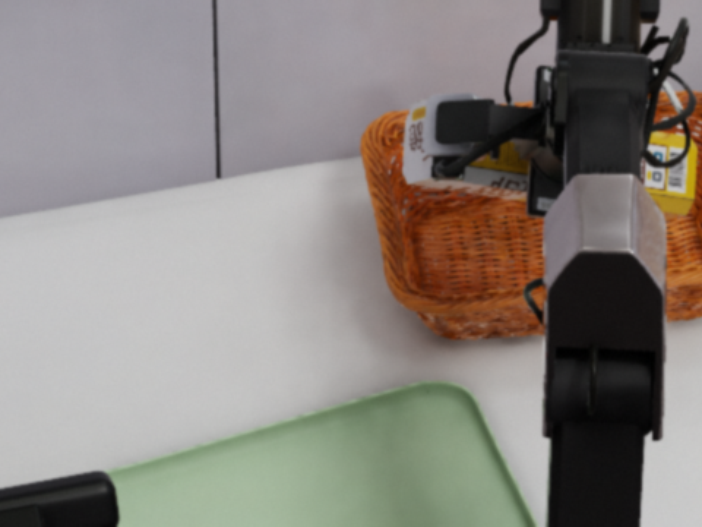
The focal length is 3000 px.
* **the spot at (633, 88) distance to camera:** 1.9 m.
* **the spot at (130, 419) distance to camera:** 2.2 m.
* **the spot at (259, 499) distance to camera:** 2.2 m.
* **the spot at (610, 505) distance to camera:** 1.9 m.
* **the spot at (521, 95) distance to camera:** 2.4 m.
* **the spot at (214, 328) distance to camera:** 2.3 m.
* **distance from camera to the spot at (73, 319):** 2.3 m.
